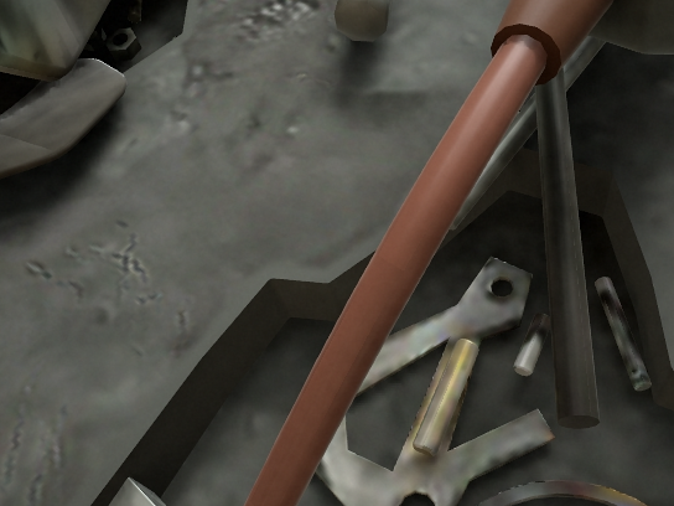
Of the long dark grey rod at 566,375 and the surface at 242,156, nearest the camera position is the long dark grey rod at 566,375.
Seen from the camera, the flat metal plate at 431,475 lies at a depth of 5.8 in.
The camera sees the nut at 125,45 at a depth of 8.7 in.
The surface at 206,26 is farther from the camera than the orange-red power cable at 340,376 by 4.4 in.
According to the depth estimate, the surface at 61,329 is 6.2 in from the camera.
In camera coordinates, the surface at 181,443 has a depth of 6.1 in.
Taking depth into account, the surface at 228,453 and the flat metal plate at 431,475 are 1.7 in apart.
